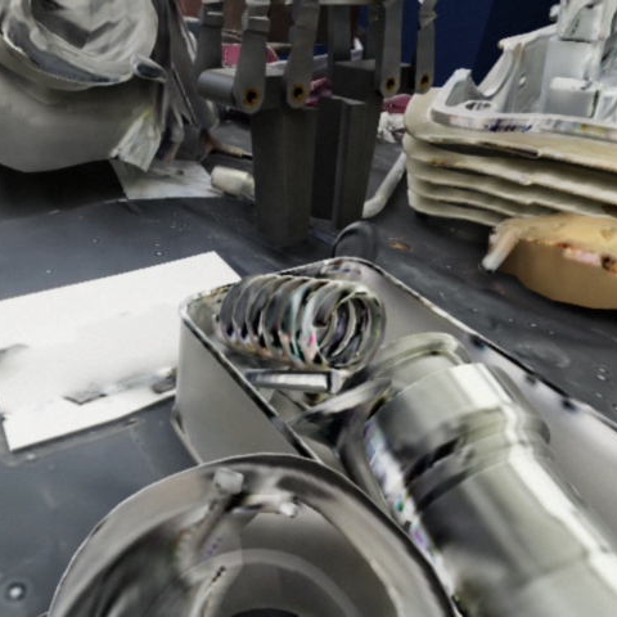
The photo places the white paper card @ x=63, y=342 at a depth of 17.7 cm.
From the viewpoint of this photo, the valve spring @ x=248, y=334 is 13.4 cm away.
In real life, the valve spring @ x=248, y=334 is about 4.1 cm long.
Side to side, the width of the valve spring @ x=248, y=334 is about 2.1 cm.
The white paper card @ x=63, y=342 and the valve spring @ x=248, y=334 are 7.4 cm apart.
